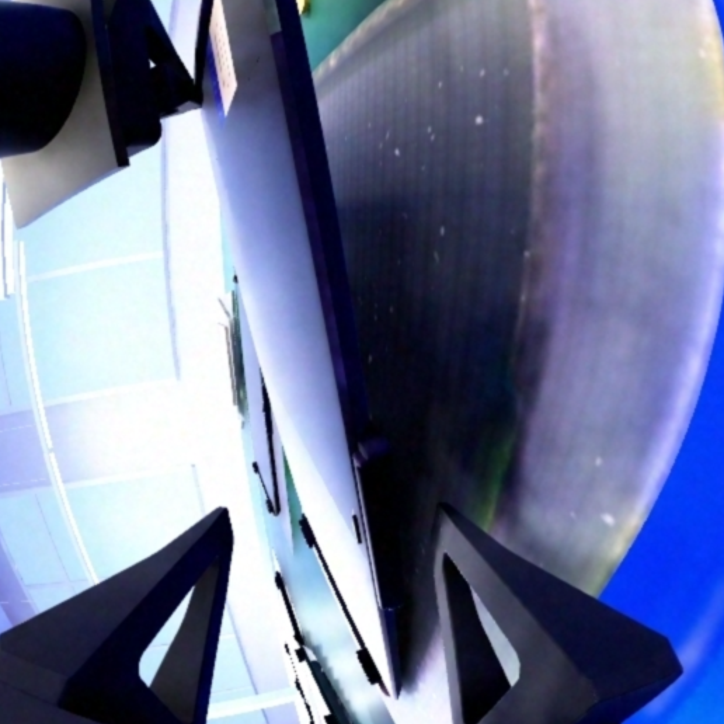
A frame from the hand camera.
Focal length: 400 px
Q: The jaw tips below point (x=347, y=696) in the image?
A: No.
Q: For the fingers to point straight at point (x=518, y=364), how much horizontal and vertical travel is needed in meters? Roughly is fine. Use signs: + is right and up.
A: [0.05, 0.05]
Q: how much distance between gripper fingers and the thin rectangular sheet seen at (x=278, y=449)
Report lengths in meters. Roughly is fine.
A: 0.38
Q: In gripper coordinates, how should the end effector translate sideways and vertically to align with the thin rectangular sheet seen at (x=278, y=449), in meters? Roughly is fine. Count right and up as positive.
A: [-0.07, -0.19]
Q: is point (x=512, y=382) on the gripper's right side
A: Yes.
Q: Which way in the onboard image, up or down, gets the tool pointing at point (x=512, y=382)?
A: up
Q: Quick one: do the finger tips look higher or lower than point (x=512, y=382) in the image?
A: Lower.
